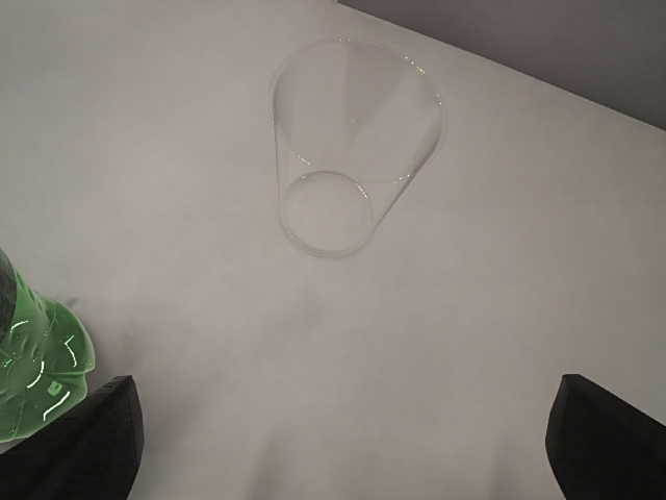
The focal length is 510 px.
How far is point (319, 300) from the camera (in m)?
0.272
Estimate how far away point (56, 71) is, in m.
0.306
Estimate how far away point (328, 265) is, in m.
0.281
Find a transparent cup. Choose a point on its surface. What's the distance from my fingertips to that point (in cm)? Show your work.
Where the fingertips would meet: pixel (347, 406), depth ≈ 12.5 cm
Transparent cup: pixel (341, 107), depth ≈ 25.8 cm
Forward = object depth - fingertip depth = 25.8 - 12.5 = 13.3 cm
Right of the fingertips ≈ 0.1 cm
Down from the fingertips ≈ -11.0 cm
Total distance = √(forward² + right² + down²) = √(13.3² + 0.1² + (-11.0)²) = 17.3 cm
